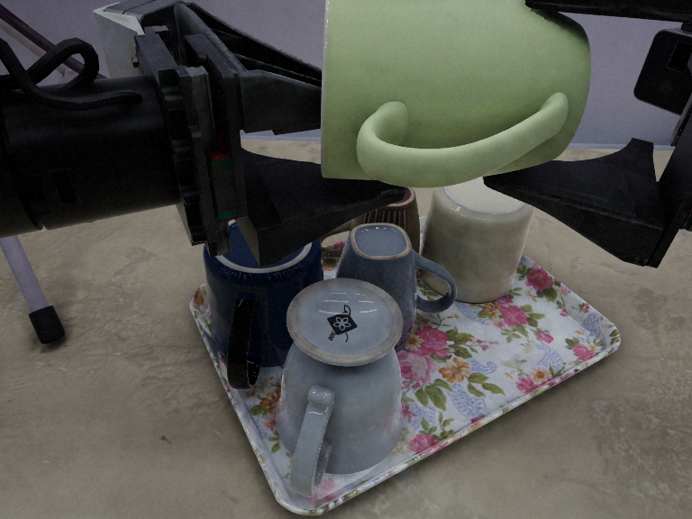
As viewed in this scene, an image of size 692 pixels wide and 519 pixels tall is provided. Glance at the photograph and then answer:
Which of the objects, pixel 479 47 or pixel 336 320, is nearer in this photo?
pixel 479 47

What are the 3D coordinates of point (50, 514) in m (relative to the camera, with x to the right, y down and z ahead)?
(-0.171, 0.148, 0.287)

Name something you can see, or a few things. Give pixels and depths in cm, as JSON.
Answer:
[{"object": "tripod", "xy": [32, 289], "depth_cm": 37.6}]

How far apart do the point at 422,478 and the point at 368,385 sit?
84mm

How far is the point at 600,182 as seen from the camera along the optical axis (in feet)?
0.783

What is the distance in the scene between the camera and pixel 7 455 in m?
0.313

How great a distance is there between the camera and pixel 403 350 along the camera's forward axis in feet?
1.270

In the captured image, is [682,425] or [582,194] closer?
[582,194]

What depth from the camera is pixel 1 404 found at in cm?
34.1

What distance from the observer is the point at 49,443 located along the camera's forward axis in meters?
0.320

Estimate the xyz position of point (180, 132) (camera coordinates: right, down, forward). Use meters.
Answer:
(-0.063, -0.048, 0.188)

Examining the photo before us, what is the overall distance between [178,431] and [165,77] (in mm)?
243

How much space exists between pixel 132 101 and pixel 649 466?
0.371 metres

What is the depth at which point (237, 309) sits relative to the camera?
0.320 m

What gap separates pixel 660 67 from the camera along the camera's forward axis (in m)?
0.294

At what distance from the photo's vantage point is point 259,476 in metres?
0.310

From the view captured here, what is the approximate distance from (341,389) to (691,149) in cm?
20.3
